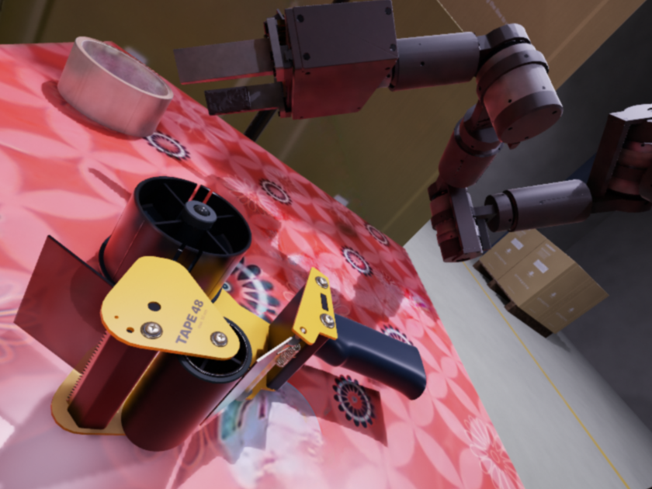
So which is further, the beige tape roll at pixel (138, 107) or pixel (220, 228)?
Comparing the beige tape roll at pixel (138, 107) with pixel (220, 228), the object at greater depth is the beige tape roll at pixel (138, 107).
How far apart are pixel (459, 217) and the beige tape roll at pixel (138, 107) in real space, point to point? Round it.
Between pixel (459, 217) and the beige tape roll at pixel (138, 107), the distance is 44 centimeters.
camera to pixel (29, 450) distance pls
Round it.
Pixel (29, 450) lies at roughly 14 centimeters from the camera.
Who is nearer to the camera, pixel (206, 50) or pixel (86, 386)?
Looking at pixel (206, 50) and pixel (86, 386), the camera sits closer to pixel (86, 386).
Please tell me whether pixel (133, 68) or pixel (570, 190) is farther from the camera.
In this photo, of pixel (133, 68) and pixel (570, 190), the more distant one is pixel (570, 190).
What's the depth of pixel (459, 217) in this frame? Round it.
The camera is separated from pixel (459, 217) by 52 centimeters.
